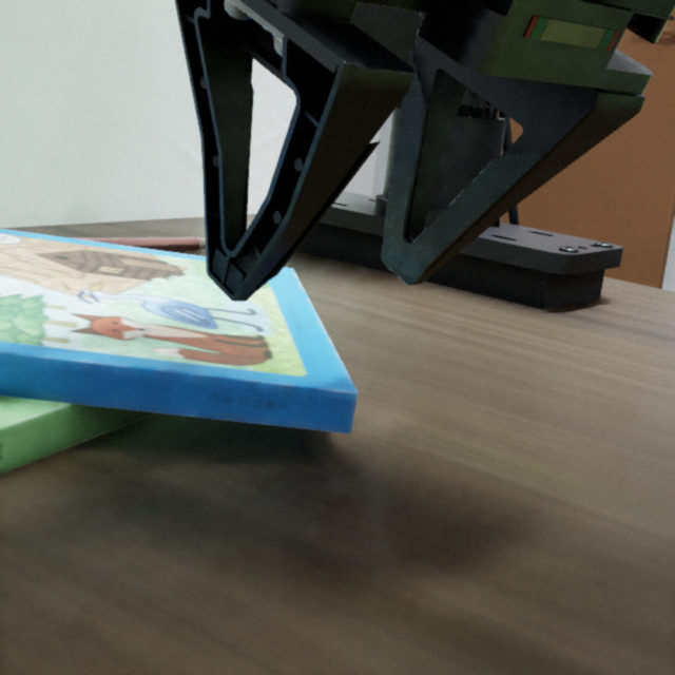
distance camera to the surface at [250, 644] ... 229 mm.
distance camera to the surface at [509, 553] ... 286 mm.
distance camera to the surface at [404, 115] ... 332 mm.
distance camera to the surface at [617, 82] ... 289 mm.
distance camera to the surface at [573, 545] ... 295 mm.
